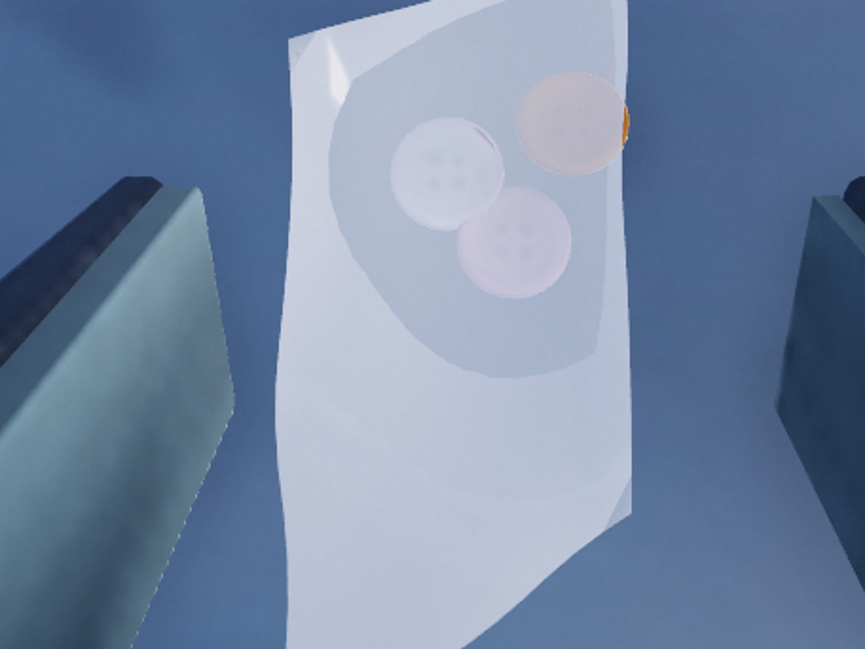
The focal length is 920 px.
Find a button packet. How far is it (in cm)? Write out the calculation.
Position in the image: (461, 416)
Edges: (278, 341), (629, 341)
Size in the image = 629 − 278 = 351 px
True size ≈ 4.3 cm
Distance from the camera = focal length × true size / size in the image = 920 × 4.3 / 351 = 11.3 cm
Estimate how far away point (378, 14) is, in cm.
12.9
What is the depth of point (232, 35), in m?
0.129
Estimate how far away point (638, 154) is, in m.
0.124
